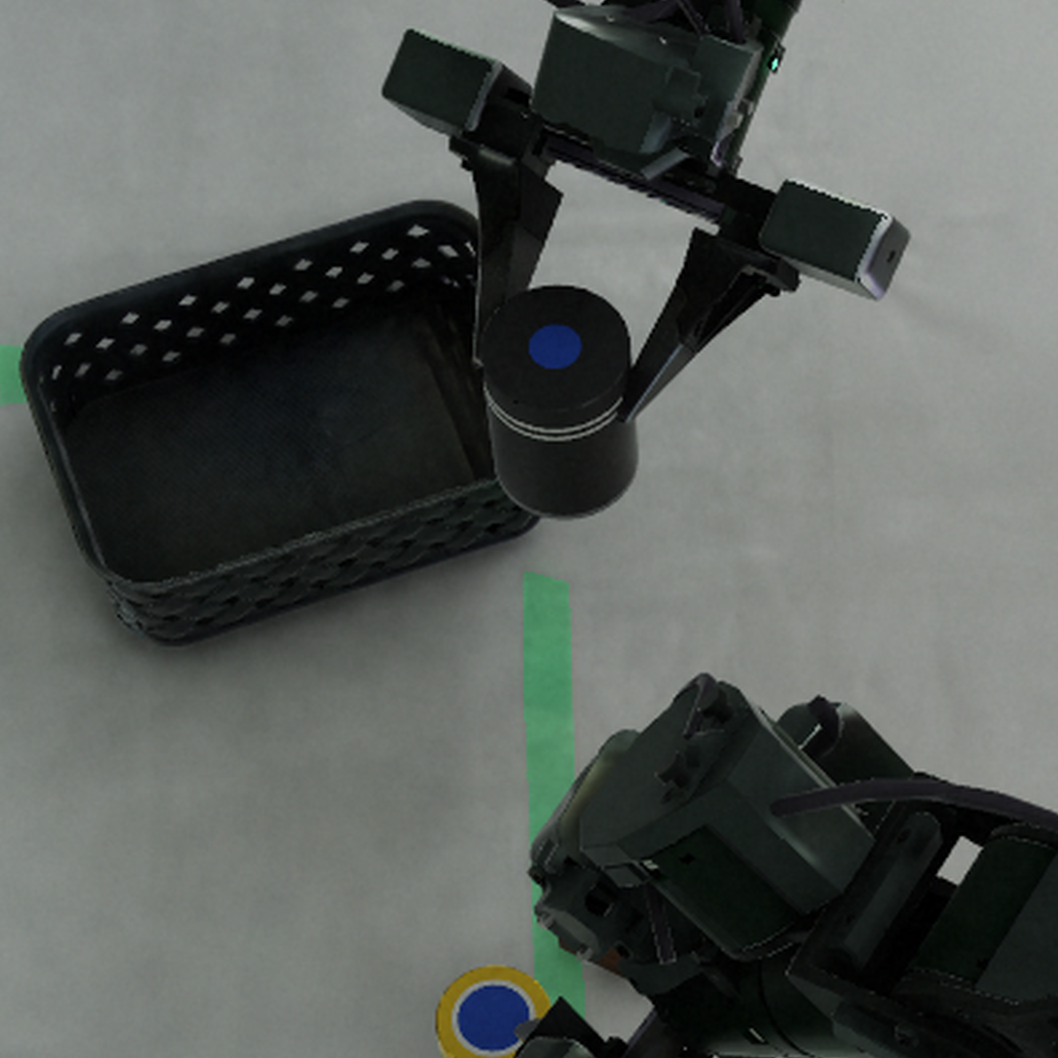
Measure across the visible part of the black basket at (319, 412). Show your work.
Real span: about 14.5 cm
Opposite edges: (234, 254), (344, 592)
Span in pixels = sqrt((344 - 234)^2 + (592 - 254)^2) = 355 px
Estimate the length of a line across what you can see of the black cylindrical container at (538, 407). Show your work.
Real span: about 4.8 cm
Opposite edges: (486, 408), (622, 398)
Span in pixels = sqrt((622 - 486)^2 + (408 - 398)^2) = 136 px
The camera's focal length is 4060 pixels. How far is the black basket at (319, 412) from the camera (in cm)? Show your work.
Depth = focal length * real span / span in pixels = 4060 * 14.5 / 355 = 165.8 cm
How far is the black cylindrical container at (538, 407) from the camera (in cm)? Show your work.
Depth = focal length * real span / span in pixels = 4060 * 4.8 / 136 = 143.3 cm
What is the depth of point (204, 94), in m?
1.746
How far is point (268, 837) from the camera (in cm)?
157.1
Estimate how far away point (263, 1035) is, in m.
1.530
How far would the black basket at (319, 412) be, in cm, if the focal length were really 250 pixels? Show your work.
Depth = focal length * real span / span in pixels = 250 * 14.5 / 355 = 10.2 cm
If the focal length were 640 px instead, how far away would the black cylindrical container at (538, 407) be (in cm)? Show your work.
Depth = focal length * real span / span in pixels = 640 * 4.8 / 136 = 22.6 cm
